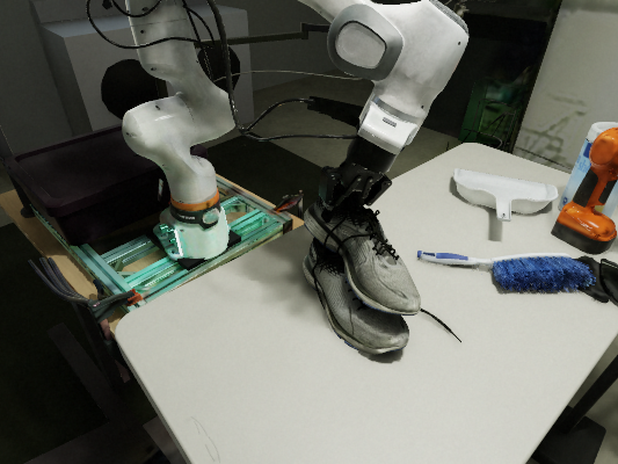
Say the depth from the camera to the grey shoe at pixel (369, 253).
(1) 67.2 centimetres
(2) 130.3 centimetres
(1) 67.2 centimetres
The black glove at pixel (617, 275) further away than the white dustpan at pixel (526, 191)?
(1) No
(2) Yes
(1) No
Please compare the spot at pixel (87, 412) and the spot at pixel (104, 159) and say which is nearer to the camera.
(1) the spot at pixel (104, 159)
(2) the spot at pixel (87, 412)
(1) the spot at pixel (104, 159)
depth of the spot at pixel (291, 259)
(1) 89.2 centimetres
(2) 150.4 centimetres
(1) 89.2 centimetres
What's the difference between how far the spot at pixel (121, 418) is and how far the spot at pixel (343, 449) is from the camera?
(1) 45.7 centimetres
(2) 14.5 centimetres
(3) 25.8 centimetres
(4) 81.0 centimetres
(4) 81.0 centimetres
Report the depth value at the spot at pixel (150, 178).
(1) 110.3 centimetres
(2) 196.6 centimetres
(1) 110.3 centimetres
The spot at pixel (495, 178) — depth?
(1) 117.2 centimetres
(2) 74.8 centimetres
(1) 117.2 centimetres
